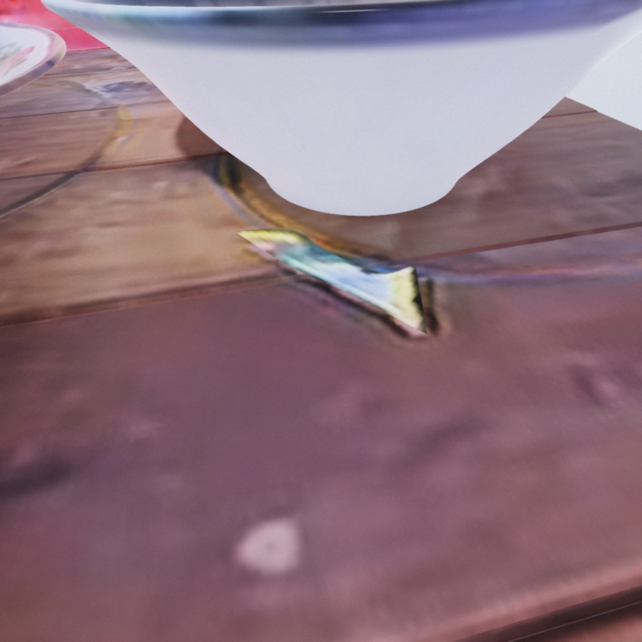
Give me the depth of the white bowl @ (362, 85). Reply in plain English.

From the viewpoint of this photo, the white bowl @ (362, 85) is 3 in away.

Give me the depth of the spot at (291, 236). Reply in plain English.

From the viewpoint of this photo, the spot at (291, 236) is 5 in away.

Give me the depth of the spot at (460, 108). Reply in plain English.

From the viewpoint of this photo, the spot at (460, 108) is 3 in away.

Give me the depth of the spot at (407, 278). Reply in plain English.

From the viewpoint of this photo, the spot at (407, 278) is 4 in away.

